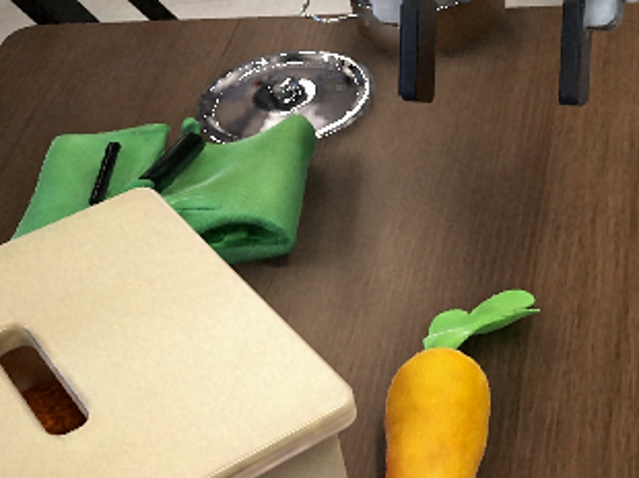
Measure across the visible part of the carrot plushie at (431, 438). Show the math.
Real size: about 4.0 cm
Opposite edges: (383, 421), (481, 457)
Size in pixels = sqrt((481 - 383)^2 + (457 - 421)^2) = 104 px
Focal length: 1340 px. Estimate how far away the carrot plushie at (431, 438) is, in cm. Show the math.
Distance = focal length * real size / size in pixels = 1340 * 4.0 / 104 = 51.5 cm
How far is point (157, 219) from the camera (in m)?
0.472
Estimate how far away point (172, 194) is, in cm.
63.0
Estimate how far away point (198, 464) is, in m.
0.379
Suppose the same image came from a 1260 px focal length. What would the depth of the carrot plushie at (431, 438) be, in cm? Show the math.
Distance = focal length * real size / size in pixels = 1260 * 4.0 / 104 = 48.5 cm
